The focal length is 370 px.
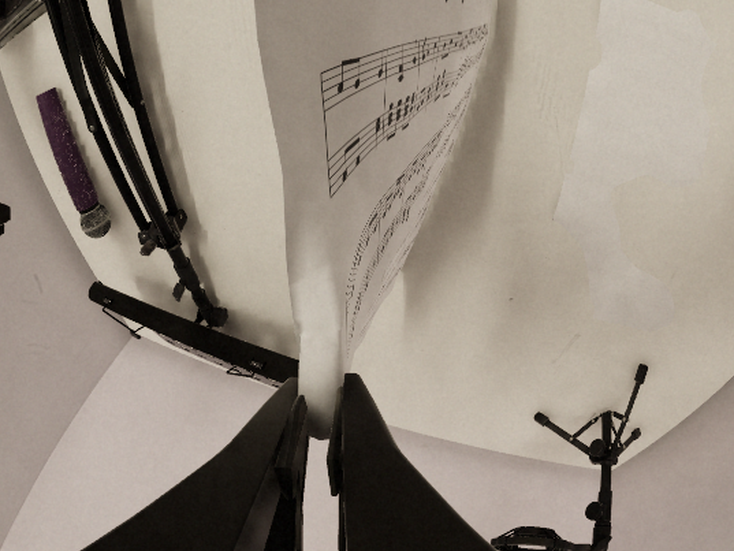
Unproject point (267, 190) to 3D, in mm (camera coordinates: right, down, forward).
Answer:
(-97, -84, 343)

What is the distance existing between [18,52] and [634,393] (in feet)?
3.04

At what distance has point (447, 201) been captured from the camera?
0.29 m

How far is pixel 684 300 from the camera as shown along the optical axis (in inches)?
10.21

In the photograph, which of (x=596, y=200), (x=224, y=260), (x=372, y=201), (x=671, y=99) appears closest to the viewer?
(x=372, y=201)

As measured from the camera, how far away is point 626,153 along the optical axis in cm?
20.8

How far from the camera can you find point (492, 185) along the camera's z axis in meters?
0.27

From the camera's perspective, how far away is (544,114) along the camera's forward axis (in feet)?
0.71

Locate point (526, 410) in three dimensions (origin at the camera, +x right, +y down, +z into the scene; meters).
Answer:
(0.227, 0.187, 0.456)

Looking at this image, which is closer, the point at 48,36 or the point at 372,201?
the point at 372,201

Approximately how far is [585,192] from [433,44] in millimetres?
206

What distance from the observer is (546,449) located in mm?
516

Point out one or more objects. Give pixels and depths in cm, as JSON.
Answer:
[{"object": "purple glittery microphone", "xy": [47, 101], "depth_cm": 30.3}, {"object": "black tripod microphone stand", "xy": [606, 453], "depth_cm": 33.8}, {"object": "white sheet music page", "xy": [384, 36], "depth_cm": 6.8}, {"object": "black folding music stand", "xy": [175, 328], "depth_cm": 43.1}]

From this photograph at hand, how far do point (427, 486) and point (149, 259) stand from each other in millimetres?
585

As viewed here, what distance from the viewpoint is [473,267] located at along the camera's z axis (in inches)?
12.90

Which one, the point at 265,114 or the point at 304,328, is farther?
the point at 265,114

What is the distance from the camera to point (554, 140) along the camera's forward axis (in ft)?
0.74

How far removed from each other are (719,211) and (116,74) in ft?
1.79
